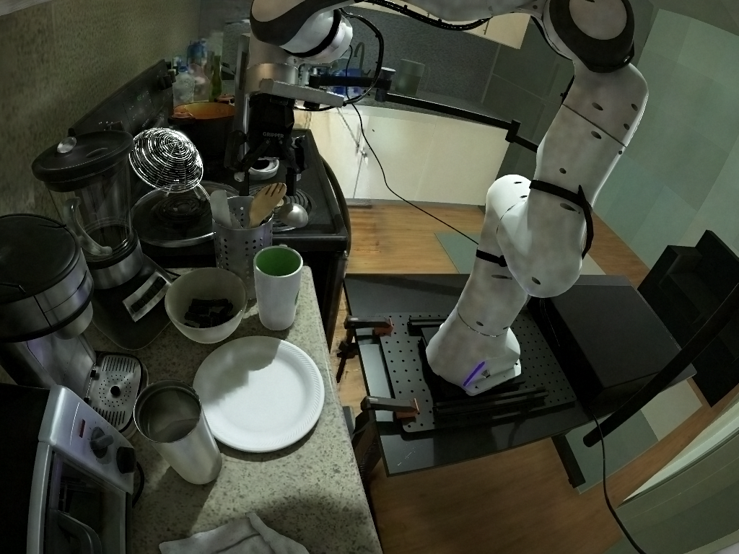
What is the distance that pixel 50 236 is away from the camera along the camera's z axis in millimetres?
311

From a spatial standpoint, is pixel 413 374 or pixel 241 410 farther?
pixel 413 374

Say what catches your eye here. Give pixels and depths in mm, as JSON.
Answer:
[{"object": "white bowl", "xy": [237, 293], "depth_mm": 665}, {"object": "wooden utensil", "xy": [260, 212], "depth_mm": 592}, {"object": "blender", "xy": [107, 219], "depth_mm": 458}, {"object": "white plate", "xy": [287, 394], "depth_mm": 582}, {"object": "white mug", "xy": [272, 273], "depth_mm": 670}, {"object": "steel tumbler", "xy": [189, 444], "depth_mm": 333}]

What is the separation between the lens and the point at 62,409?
274 mm

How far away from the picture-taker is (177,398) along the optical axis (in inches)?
15.15

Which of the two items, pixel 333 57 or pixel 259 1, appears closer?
pixel 259 1

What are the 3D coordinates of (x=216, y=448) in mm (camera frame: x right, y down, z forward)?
(-209, 235, 431)

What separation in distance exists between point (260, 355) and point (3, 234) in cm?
47.0

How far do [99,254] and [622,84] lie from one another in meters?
0.768

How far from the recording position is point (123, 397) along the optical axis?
18.67 inches

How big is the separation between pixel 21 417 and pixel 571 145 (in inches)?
28.84

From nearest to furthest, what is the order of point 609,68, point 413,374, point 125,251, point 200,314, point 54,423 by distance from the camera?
point 54,423 → point 609,68 → point 125,251 → point 200,314 → point 413,374

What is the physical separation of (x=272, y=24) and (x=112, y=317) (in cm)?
53.6

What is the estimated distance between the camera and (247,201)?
69.6cm

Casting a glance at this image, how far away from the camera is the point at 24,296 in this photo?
25.0cm

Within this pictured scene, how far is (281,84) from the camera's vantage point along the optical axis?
1.447 ft

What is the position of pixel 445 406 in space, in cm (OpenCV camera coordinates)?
(14.8, 25.2, 66.6)

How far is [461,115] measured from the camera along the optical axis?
2.676 ft
